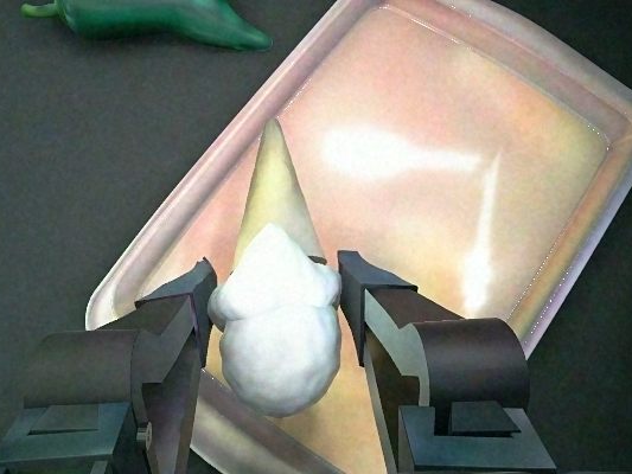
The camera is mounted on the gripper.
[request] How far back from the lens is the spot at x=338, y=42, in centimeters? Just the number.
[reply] 26
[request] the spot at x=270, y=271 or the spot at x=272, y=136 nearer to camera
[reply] spot at x=270, y=271
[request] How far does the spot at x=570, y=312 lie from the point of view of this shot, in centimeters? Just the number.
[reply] 23
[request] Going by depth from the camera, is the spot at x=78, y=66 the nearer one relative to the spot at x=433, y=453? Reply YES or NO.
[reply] NO
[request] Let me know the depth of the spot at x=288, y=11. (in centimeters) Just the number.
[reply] 26
